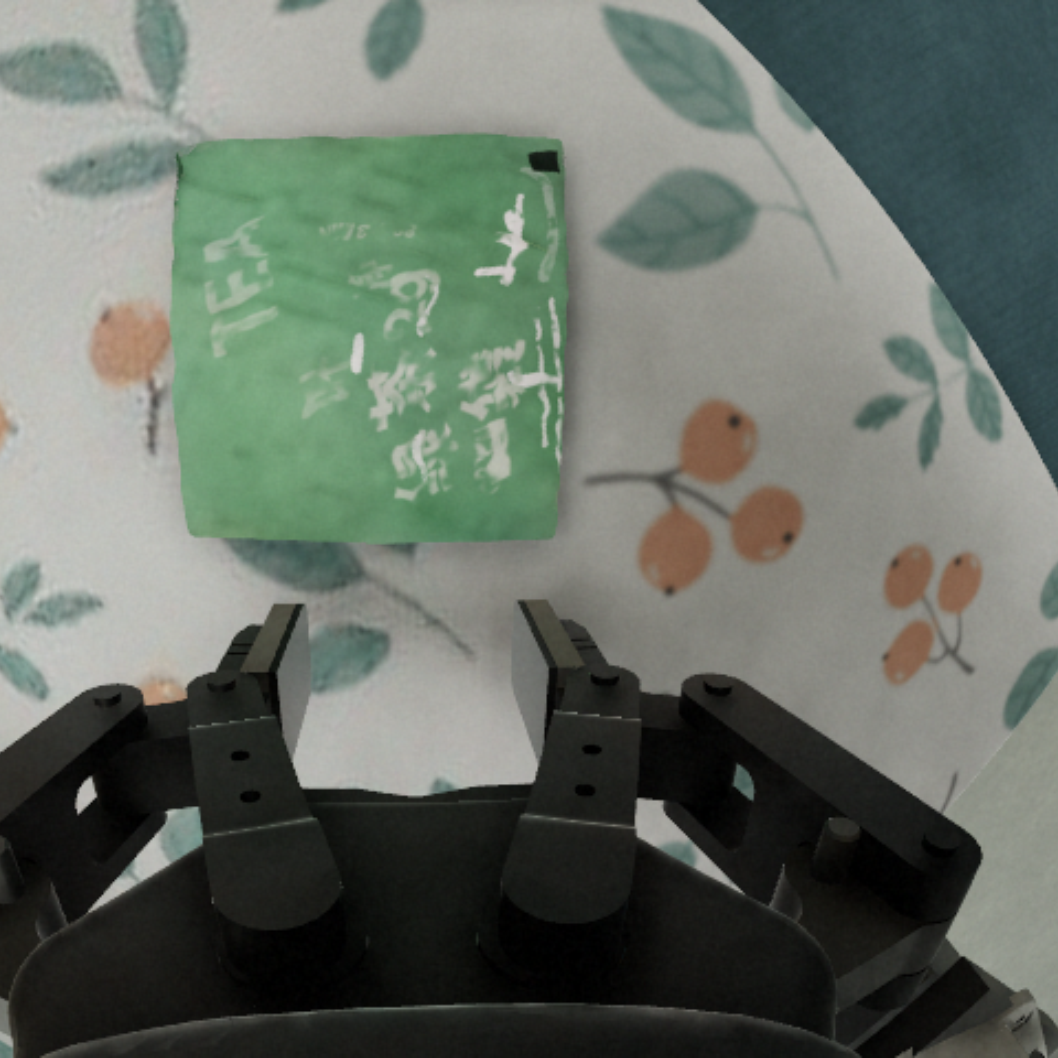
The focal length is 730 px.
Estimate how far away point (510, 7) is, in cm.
14.5
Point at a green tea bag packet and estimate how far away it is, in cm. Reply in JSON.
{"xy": [358, 320], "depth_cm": 15.8}
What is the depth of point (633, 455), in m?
0.175
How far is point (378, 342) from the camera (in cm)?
15.9
